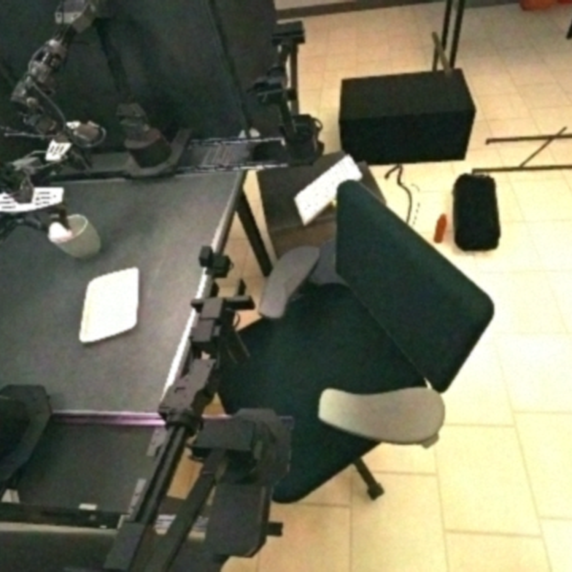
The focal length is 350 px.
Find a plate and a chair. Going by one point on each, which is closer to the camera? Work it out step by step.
Plate: pixel (113, 312), depth ≈ 91.3 cm
Chair: pixel (312, 347), depth ≈ 103.3 cm
Compare the depths: 91.3 < 103.3
Closer to the camera: plate
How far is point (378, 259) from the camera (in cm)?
87.5
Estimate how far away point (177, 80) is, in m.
1.193
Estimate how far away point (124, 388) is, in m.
0.786
